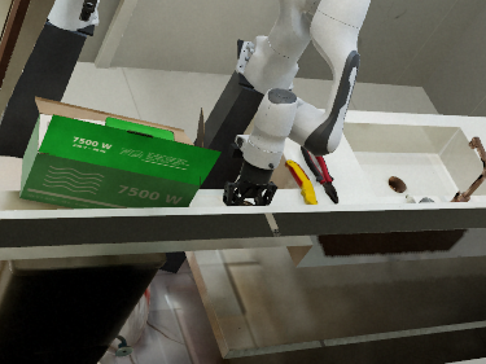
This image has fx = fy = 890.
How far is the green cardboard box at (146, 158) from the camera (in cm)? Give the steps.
Physical size: about 41.5 cm
Opposite edges: (25, 151), (215, 163)
Size in the image = sqrt((215 - 25)^2 + (163 - 151)^2) = 190 px
Depth = focal length * physical size / size in the image = 890 * 41.5 / 190 = 194.4 cm
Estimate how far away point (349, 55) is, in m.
2.023
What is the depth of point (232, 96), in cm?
265.0
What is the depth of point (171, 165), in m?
1.934
